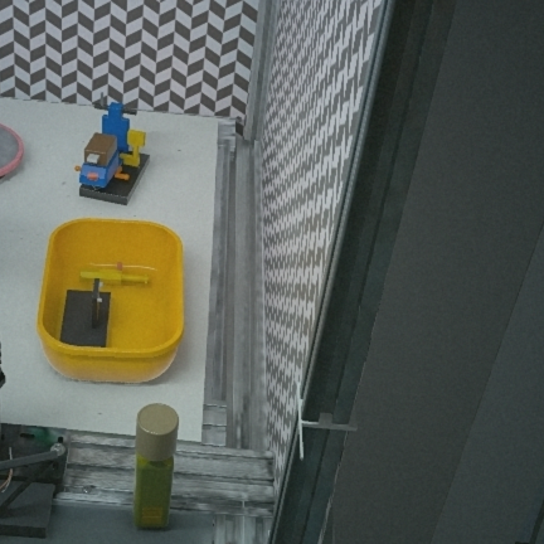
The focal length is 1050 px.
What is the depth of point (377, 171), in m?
0.550
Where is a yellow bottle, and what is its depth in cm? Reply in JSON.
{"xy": [151, 480], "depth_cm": 98.7}
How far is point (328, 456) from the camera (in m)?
0.671
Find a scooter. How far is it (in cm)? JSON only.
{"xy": [97, 151], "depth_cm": 142.0}
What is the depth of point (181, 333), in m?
1.171
